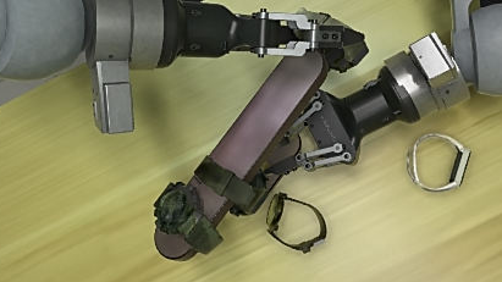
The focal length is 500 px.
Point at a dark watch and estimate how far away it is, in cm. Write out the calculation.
Location: (276, 217)
Endpoints: (267, 211), (326, 237)
Apparent size = sqrt((326 - 267)^2 + (237 - 211)^2) = 64 px
Physical size ≈ 7.6 cm
Depth = focal length * physical size / apparent size = 500 * 7.6 / 64 = 59.4 cm
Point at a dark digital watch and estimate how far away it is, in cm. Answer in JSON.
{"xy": [249, 204], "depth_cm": 47.3}
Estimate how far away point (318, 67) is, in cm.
48.9
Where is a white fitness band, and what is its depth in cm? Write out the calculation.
Location: (465, 153)
Endpoints: (428, 191), (444, 134)
Apparent size = sqrt((444 - 428)^2 + (191 - 134)^2) = 59 px
Physical size ≈ 6.9 cm
Depth = focal length * physical size / apparent size = 500 * 6.9 / 59 = 58.5 cm
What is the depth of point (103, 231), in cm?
64.0
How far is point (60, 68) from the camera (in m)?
0.390
